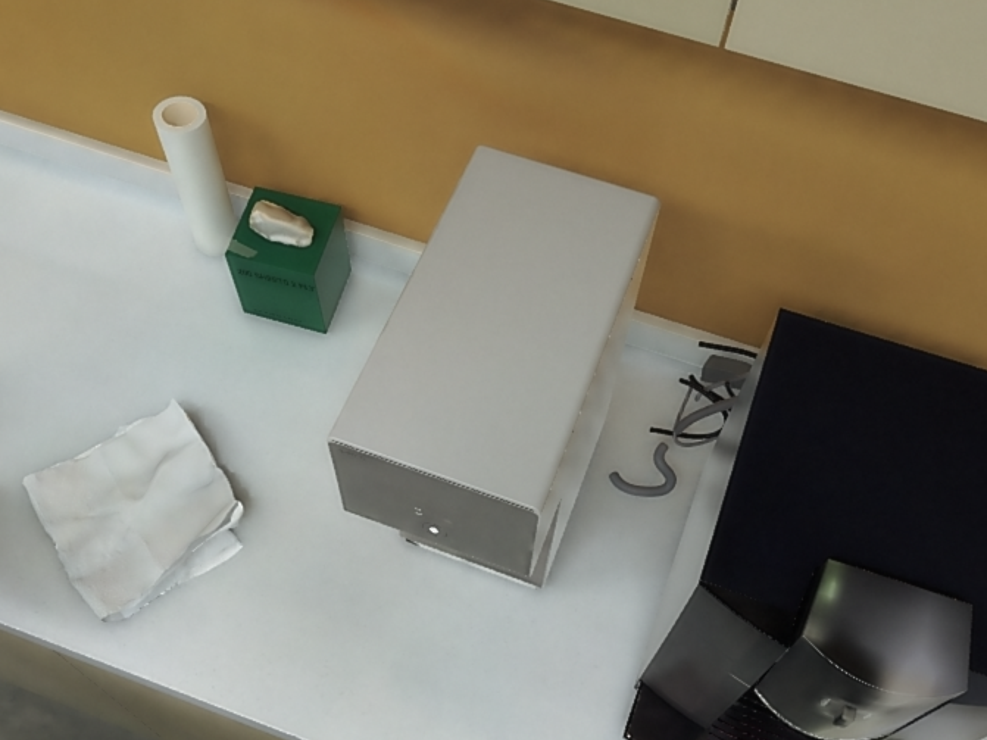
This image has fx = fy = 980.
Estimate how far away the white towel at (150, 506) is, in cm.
106.0
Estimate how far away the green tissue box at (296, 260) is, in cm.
122.5
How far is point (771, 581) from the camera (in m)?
0.775
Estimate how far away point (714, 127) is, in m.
0.946
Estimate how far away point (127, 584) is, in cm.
106.7
